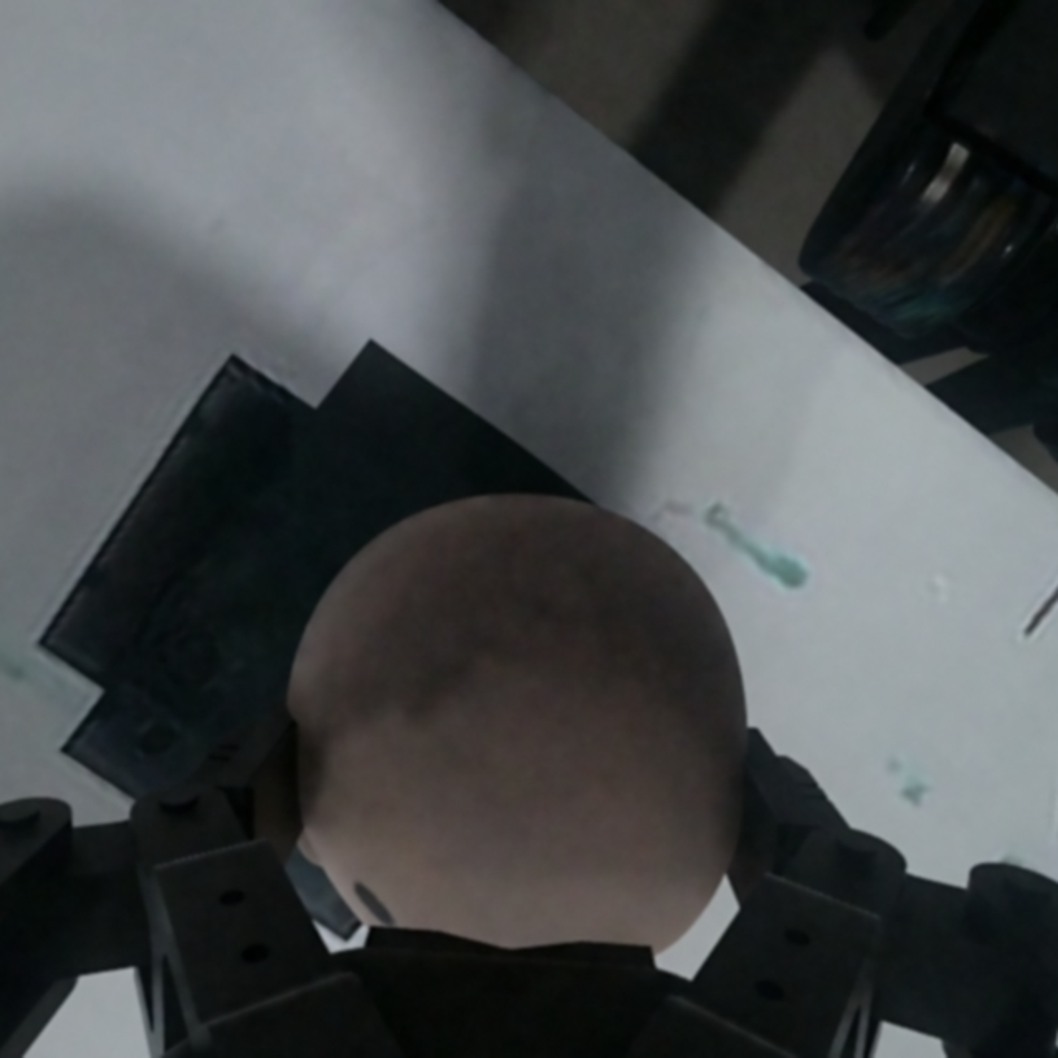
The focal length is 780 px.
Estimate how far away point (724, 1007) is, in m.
0.067
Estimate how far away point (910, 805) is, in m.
0.228
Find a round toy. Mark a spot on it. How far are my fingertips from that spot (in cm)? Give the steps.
Where the fingertips would meet: pixel (514, 754), depth ≈ 15.1 cm
Round toy: pixel (455, 754), depth ≈ 11.7 cm
Forward = object depth - fingertip depth = 11.7 - 15.1 = -3.4 cm
Right of the fingertips ≈ -1.0 cm
Down from the fingertips ≈ -1.0 cm
Distance = √(forward² + right² + down²) = √((-3.4)² + (-1.0)² + (-1.0)²) = 3.7 cm
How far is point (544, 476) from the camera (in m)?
0.217
